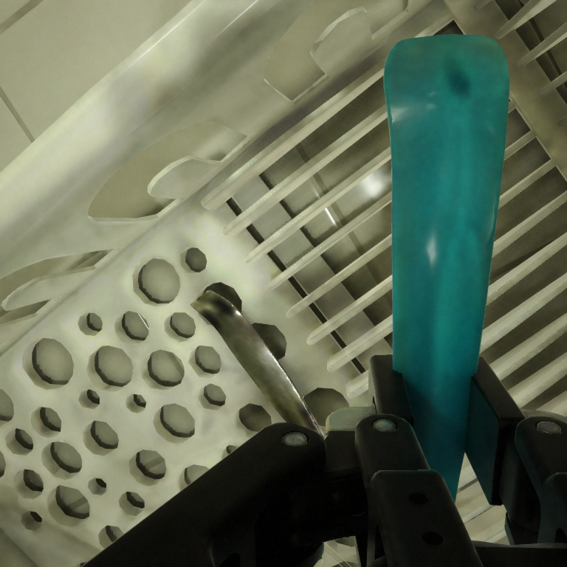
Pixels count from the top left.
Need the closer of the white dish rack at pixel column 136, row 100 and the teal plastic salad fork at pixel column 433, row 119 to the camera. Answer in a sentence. Between the teal plastic salad fork at pixel column 433, row 119 and the white dish rack at pixel column 136, row 100, the nearer to the camera turns out to be the teal plastic salad fork.
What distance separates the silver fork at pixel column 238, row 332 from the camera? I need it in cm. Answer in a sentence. The z-distance from the camera to the silver fork at pixel column 238, row 332 is 28.4cm.
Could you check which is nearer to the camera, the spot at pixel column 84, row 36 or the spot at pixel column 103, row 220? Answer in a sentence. The nearer to the camera, of the spot at pixel column 84, row 36 and the spot at pixel column 103, row 220, is the spot at pixel column 103, row 220.
